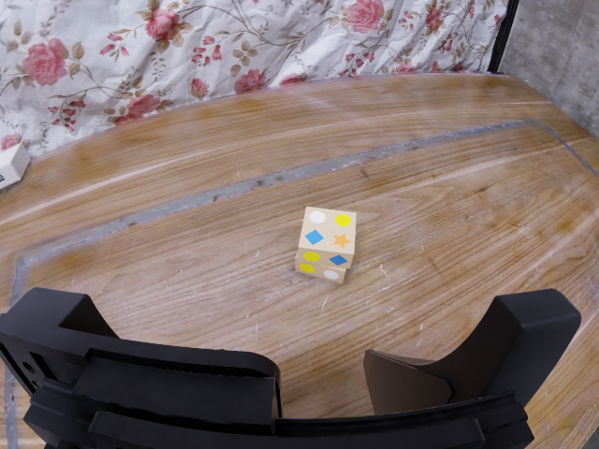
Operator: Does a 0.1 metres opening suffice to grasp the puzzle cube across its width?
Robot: yes
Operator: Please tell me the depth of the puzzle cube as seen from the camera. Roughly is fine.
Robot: 0.27 metres
